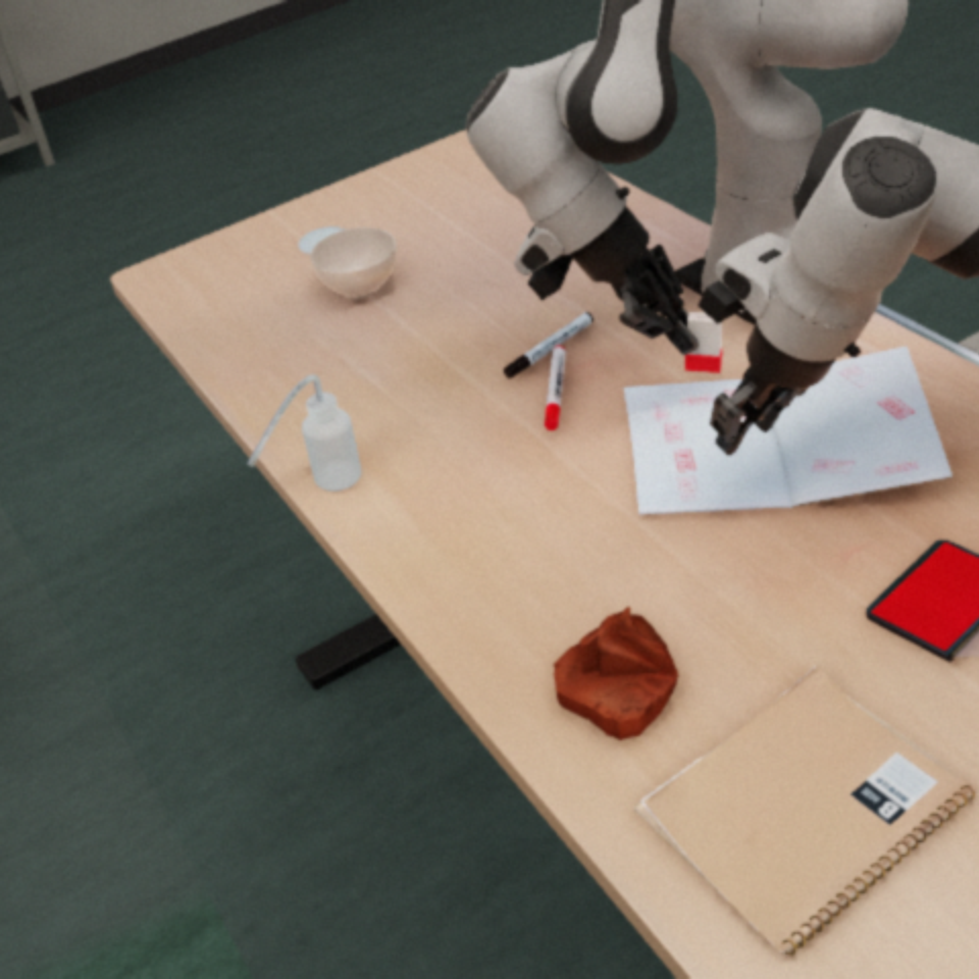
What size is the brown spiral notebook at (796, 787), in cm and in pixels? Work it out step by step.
Physical size ≈ 15.4 cm
Edge pixels: (744, 728), (876, 879)
Size in pixels = √((876 - 744)² + (879 - 728)²) = 201 px
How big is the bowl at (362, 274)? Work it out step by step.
Physical size ≈ 11.0 cm
Edge pixels: (316, 273), (397, 253)
Size in pixels = √((397 - 316)² + (273 - 253)²) = 83 px
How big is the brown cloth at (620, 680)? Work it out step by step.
Physical size ≈ 9.0 cm
Edge pixels: (580, 640), (656, 716)
Size in pixels = √((656 - 580)² + (716 - 640)²) = 107 px
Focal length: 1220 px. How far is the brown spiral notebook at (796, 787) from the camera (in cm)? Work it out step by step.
Depth = focal length × physical size / size in pixels = 1220 × 15.4 / 201 = 93.5 cm
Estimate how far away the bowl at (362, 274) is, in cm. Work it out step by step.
Depth = focal length × physical size / size in pixels = 1220 × 11.0 / 83 = 161.7 cm
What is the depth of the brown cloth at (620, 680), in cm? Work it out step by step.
Depth = focal length × physical size / size in pixels = 1220 × 9.0 / 107 = 102.6 cm
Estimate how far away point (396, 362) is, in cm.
151.2
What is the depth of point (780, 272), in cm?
100.6
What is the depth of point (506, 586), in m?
1.19
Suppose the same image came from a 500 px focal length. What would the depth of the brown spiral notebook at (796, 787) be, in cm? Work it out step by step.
Depth = focal length × physical size / size in pixels = 500 × 15.4 / 201 = 38.3 cm
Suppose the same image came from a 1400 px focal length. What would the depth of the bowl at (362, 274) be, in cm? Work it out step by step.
Depth = focal length × physical size / size in pixels = 1400 × 11.0 / 83 = 185.5 cm
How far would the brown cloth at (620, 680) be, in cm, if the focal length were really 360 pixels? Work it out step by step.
Depth = focal length × physical size / size in pixels = 360 × 9.0 / 107 = 30.3 cm
